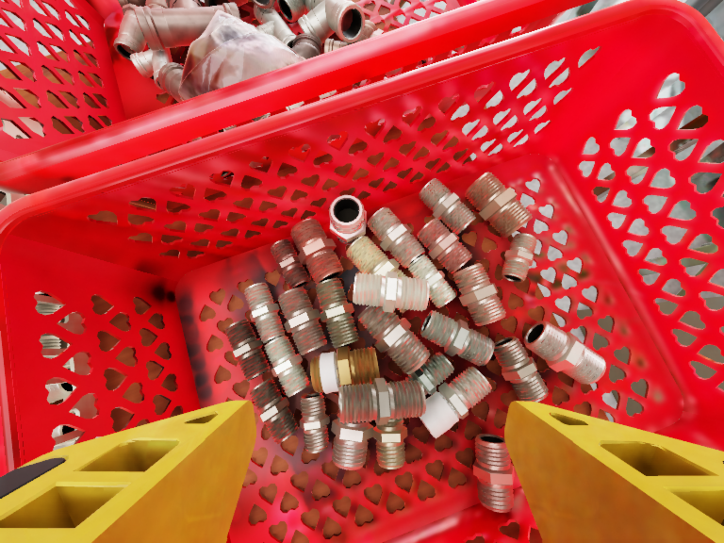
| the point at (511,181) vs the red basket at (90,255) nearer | The red basket at (90,255) |
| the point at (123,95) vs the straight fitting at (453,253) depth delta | 2.0 inches |
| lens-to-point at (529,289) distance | 7.9 inches |
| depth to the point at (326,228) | 8.3 inches |
